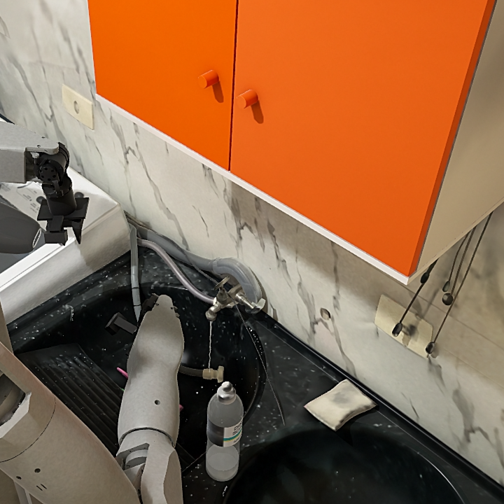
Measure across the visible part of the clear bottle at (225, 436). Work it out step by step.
True span ≈ 6.1 cm
Edges: (207, 436), (240, 437)
Span in the image = sqrt((240 - 207)^2 + (437 - 436)^2) = 33 px
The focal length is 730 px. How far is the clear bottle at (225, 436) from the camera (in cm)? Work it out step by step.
Depth = focal length * true span / span in the image = 730 * 6.1 / 33 = 134.9 cm
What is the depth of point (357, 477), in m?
1.562
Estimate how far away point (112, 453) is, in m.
1.475
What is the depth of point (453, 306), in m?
1.270
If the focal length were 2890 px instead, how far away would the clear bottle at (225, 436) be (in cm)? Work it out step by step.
Depth = focal length * true span / span in the image = 2890 * 6.1 / 33 = 534.2 cm
